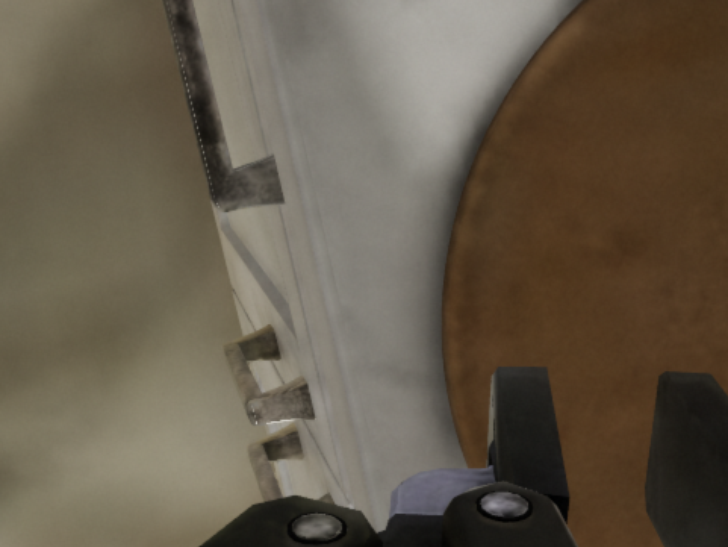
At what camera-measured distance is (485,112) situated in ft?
0.884

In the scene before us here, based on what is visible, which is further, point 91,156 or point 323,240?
point 91,156

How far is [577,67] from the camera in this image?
263mm

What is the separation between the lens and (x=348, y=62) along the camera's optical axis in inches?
10.32

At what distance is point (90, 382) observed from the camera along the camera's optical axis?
1203 millimetres

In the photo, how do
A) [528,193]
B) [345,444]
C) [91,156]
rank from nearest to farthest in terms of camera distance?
1. [528,193]
2. [345,444]
3. [91,156]

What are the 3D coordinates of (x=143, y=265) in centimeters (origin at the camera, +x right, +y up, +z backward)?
(-21.3, 0.7, -119.6)

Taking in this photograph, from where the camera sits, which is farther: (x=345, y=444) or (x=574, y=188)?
(x=345, y=444)

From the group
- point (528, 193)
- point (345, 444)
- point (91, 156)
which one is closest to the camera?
point (528, 193)

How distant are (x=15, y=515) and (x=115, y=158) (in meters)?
0.363

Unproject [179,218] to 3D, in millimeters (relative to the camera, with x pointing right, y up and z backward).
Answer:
(-178, 52, -1196)

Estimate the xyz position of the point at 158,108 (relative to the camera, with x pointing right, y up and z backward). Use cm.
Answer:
(-19.5, 15.6, -117.6)

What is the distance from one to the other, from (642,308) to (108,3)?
96.4 centimetres

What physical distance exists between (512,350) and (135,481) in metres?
1.009

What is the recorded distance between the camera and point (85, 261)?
46.64 inches

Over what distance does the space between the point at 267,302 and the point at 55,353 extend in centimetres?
54.3

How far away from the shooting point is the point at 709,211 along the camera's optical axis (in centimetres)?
27.3

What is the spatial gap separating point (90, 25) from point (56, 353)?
31.2cm

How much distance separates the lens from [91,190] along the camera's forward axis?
1.176 metres

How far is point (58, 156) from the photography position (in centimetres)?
116.5

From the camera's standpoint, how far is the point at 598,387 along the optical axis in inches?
10.82

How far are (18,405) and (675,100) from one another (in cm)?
102.1

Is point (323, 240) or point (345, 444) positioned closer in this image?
point (323, 240)
